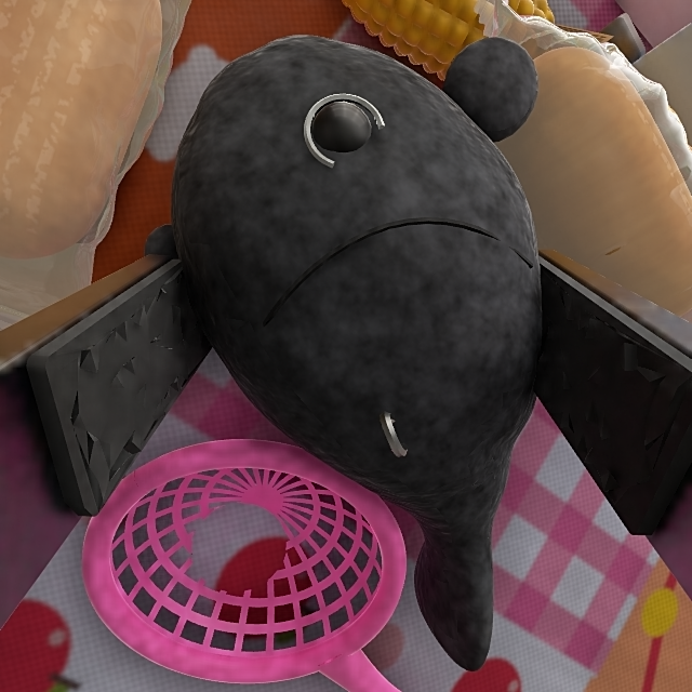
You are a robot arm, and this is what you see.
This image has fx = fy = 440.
The range from the camera to the pink toy scoop net at <224, 457> is 8.4 centimetres.
distance from the pink toy scoop net at <224, 457> to point <302, 520> is roughly 4.8 centimetres
The distance from the dark grey plush toy at <398, 231> to point <531, 371> is 3.6 centimetres.
Of the two, point <302, 520> and point <351, 58>, the farther is point <302, 520>.
The distance from the camera to the dark grey plush toy at <398, 231> is 6.3 centimetres.
From where the picture was taken, point <531, 371> is about 7.8 centimetres away.
